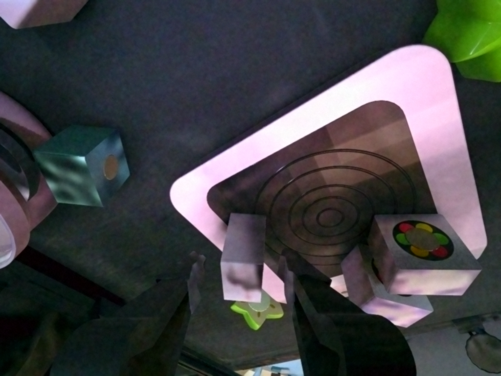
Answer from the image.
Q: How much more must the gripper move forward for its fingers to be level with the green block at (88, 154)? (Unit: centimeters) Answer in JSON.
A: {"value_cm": 1.2}
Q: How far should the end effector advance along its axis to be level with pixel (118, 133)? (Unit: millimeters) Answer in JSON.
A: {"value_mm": 43}
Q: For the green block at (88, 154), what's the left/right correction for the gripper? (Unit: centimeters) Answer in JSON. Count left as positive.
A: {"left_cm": 8.5}
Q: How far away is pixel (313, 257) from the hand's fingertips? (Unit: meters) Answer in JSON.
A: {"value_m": 0.058}
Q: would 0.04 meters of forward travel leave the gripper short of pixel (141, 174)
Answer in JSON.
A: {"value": true}
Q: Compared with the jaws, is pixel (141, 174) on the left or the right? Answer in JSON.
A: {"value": "left"}
